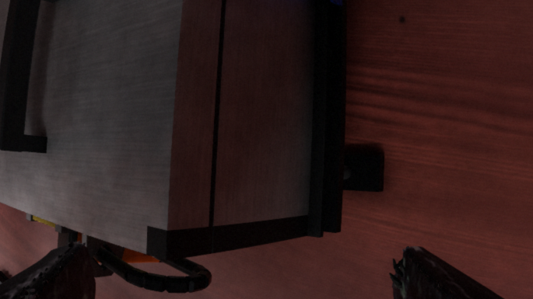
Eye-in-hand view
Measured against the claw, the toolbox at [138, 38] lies left.
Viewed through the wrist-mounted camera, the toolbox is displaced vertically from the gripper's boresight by 0.7 inches up.
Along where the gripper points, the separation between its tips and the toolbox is 4.7 inches.
